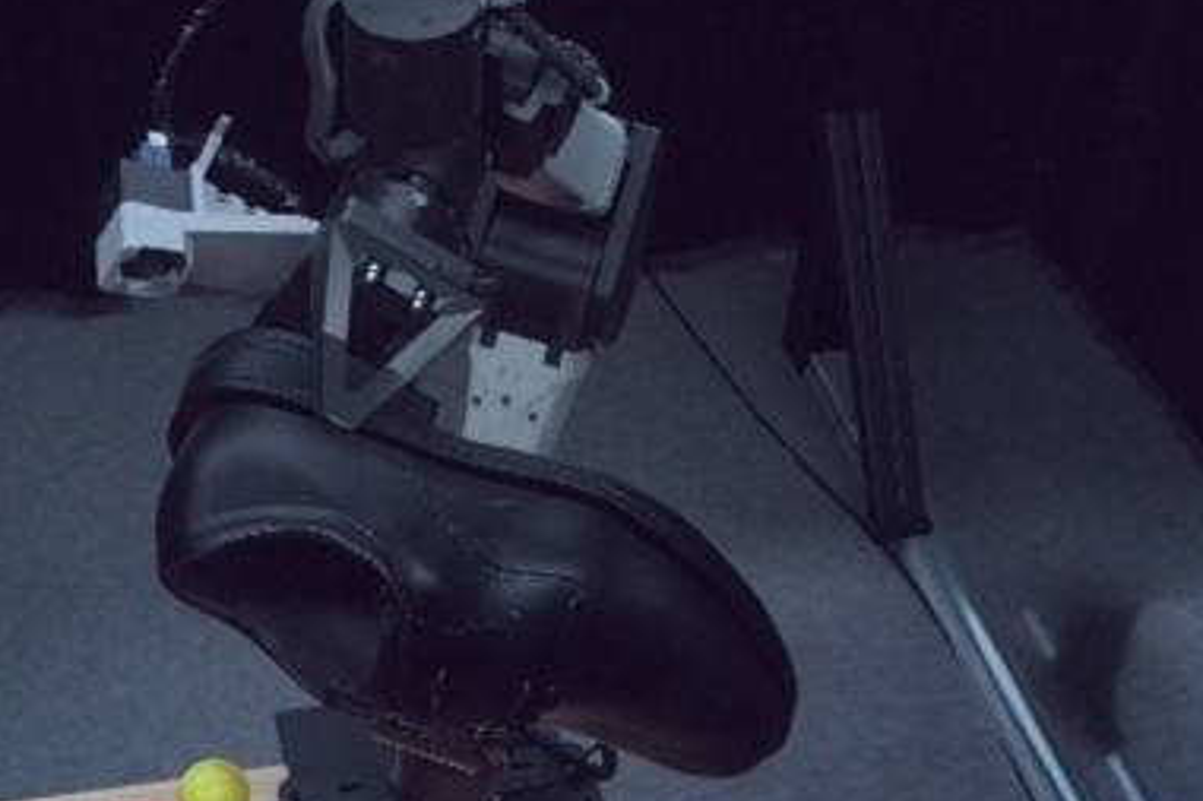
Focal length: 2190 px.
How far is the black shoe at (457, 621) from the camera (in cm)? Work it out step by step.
Actual span: about 11.7 cm
Endpoints: (407, 734), (534, 452)
Span in the image = sqrt((534 - 407)^2 + (734 - 452)^2) = 309 px
Depth = focal length * actual span / span in the image = 2190 * 11.7 / 309 = 82.9 cm
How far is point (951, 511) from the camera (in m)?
2.735
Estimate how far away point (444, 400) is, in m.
2.828
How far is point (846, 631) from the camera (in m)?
2.544
